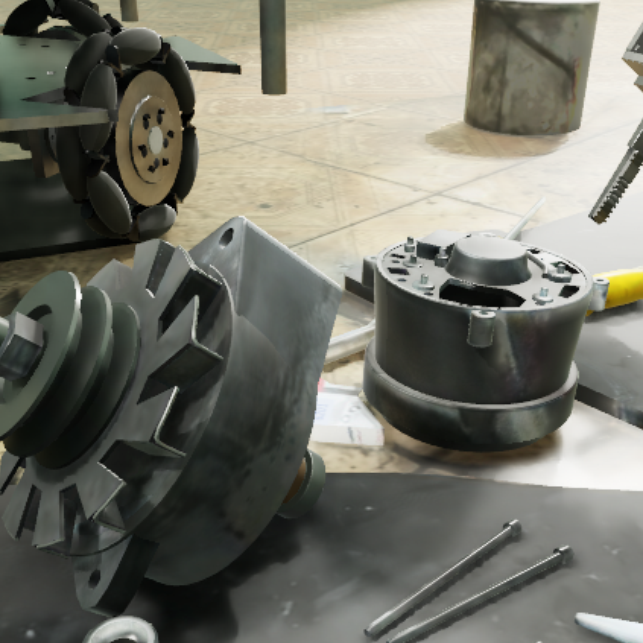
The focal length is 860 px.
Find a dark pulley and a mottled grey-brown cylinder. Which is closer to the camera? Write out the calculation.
Dark pulley: at (104, 333), depth ≈ 32.0 cm
Mottled grey-brown cylinder: at (516, 67), depth ≈ 110.5 cm
Comparison: 32.0 < 110.5
Closer: dark pulley
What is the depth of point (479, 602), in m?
0.376
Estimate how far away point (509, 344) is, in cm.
44.3
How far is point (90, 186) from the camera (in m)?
0.683
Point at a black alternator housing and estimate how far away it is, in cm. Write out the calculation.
Position in the image: (441, 344)
Edges: (439, 446), (496, 235)
Apparent size = sqrt((496 - 439)^2 + (446 - 235)^2) = 219 px
Actual size ≈ 12.3 cm
Distance = focal length * actual size / apparent size = 860 * 12.3 / 219 = 48.3 cm
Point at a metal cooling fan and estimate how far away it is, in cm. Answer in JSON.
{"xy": [169, 365], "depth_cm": 31.6}
